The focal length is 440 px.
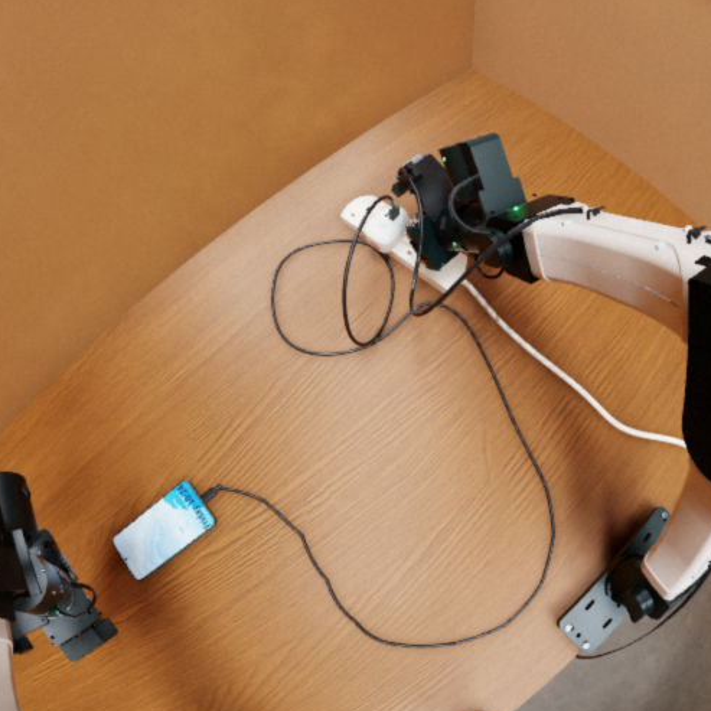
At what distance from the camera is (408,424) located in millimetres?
549

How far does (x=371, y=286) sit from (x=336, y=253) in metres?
0.078

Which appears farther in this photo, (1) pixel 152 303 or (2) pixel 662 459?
(1) pixel 152 303

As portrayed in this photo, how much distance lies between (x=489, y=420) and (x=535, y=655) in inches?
12.62

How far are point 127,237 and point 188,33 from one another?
0.293 meters

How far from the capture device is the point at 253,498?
1.757ft

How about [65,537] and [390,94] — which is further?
[390,94]

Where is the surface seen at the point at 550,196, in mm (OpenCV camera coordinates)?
(181, -141, 356)

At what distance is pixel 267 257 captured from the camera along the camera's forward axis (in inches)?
25.60

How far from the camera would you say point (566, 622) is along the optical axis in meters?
0.419

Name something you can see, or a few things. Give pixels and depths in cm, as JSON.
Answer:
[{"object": "phone", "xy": [175, 511], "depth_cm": 52.8}, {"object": "white charger plug adapter", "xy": [385, 241], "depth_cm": 57.4}]

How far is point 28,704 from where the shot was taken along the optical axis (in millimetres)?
430

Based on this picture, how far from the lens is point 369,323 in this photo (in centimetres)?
59.8

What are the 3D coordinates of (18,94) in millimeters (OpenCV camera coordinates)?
(-342, -256, 291)

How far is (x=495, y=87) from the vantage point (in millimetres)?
737

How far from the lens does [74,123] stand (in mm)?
365

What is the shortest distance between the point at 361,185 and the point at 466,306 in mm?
269

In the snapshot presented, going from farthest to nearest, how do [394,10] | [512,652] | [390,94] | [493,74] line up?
[493,74]
[390,94]
[394,10]
[512,652]
